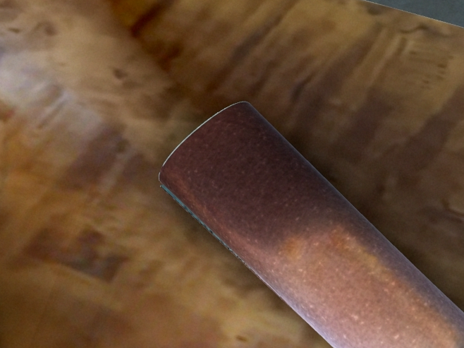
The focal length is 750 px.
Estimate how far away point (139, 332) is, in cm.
21.8
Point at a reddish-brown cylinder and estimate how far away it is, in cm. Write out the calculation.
Position in the image: (321, 277)
Endpoints: (287, 304), (368, 220)
Size in pixels = √((368 - 287)² + (304 - 220)²) = 117 px
True size ≈ 3.2 cm
Depth = focal length × true size / size in pixels = 750 × 3.2 / 117 = 20.5 cm
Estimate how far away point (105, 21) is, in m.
0.26
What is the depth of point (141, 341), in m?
0.22
